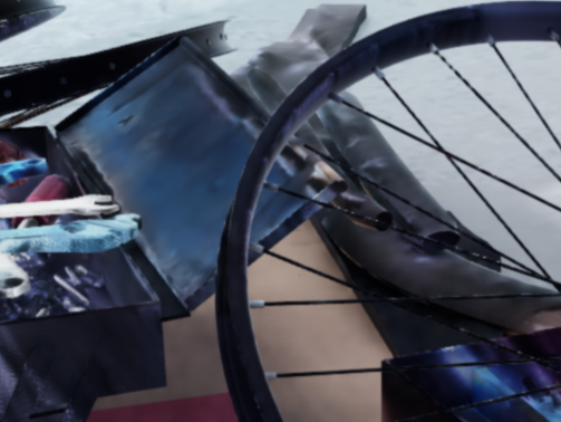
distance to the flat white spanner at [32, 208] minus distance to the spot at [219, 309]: 0.3 metres.
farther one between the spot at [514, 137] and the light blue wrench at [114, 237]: The spot at [514, 137].
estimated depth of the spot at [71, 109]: 2.0 metres.
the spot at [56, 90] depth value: 1.5 metres.
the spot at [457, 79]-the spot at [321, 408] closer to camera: The spot at [321, 408].
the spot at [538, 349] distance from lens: 1.2 metres.
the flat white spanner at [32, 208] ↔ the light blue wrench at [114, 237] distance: 0.1 metres.
